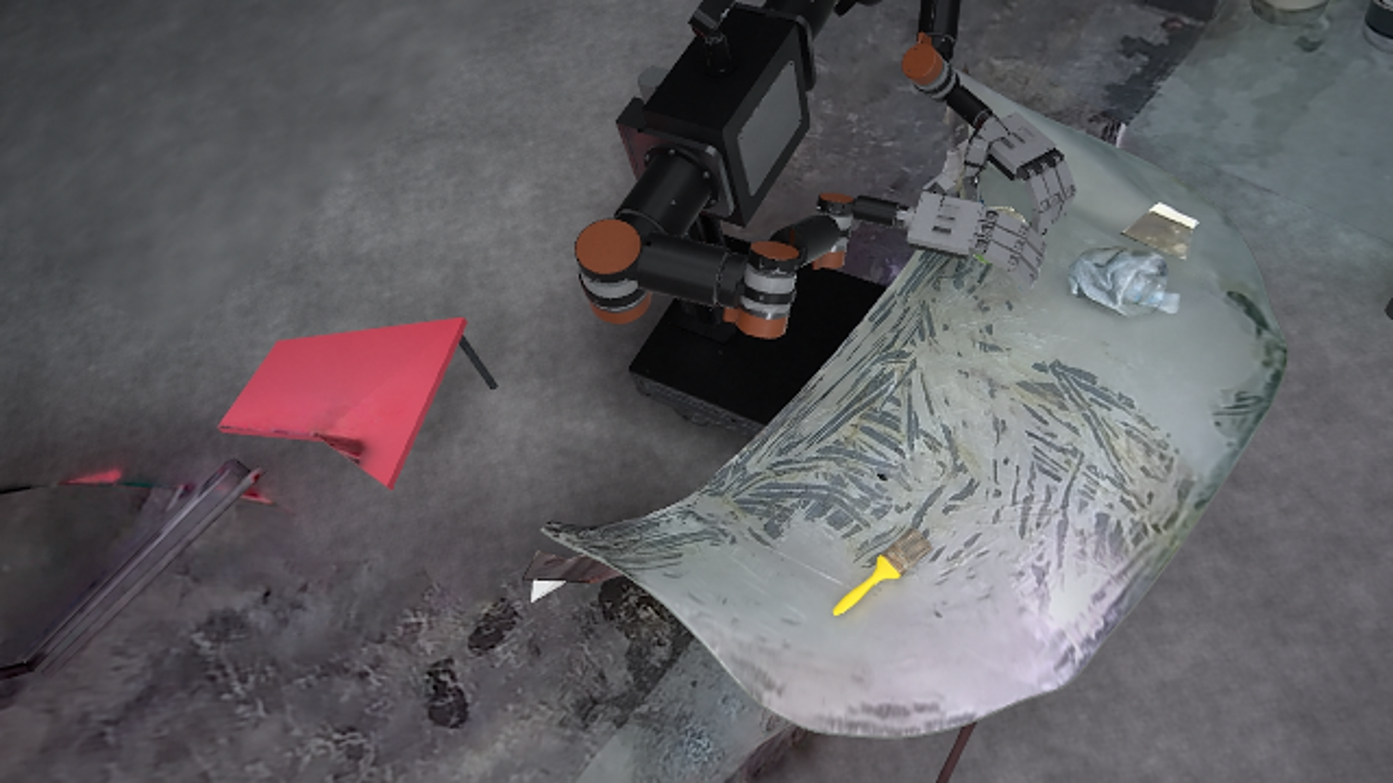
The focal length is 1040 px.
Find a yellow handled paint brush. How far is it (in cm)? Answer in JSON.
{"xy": [906, 547], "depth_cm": 181.6}
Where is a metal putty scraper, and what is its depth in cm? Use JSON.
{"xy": [1154, 231], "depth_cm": 207.5}
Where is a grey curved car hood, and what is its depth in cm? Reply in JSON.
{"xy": [1039, 468], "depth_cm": 184.6}
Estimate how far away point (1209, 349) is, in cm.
192.3
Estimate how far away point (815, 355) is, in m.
2.766
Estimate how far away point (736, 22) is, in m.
2.076
